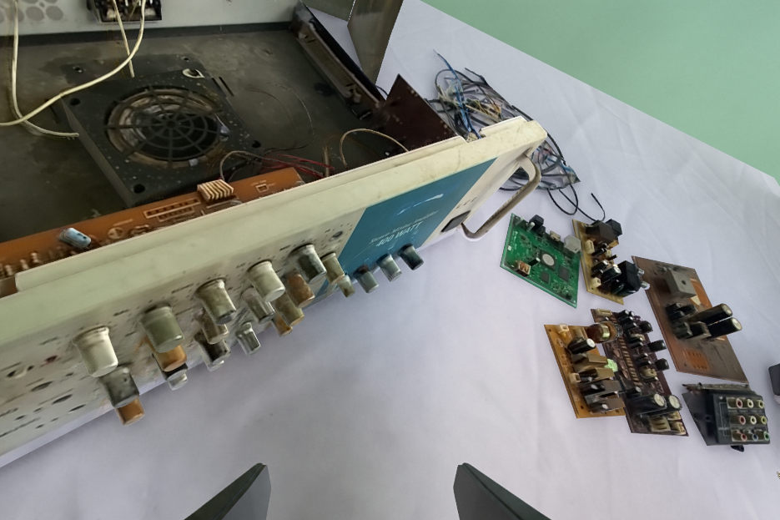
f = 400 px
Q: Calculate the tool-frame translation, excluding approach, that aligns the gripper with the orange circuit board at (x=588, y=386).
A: right by 8.8 in, down by 7.6 in
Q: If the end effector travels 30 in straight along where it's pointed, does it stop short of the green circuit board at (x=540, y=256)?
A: nope
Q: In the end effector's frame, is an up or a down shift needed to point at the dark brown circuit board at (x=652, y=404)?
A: down
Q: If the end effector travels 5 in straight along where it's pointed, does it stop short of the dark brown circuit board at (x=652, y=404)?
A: yep
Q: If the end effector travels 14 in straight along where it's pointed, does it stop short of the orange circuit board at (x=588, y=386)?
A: nope
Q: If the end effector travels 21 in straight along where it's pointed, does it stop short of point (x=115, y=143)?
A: nope
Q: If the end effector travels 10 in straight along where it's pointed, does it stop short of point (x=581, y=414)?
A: nope
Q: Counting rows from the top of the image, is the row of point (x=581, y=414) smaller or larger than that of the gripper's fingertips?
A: smaller
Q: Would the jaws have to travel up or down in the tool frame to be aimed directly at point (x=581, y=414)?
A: down
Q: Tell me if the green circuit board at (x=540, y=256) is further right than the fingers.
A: yep
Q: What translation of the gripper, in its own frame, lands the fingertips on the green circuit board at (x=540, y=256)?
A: right by 8.6 in, down by 5.1 in, forward by 13.8 in
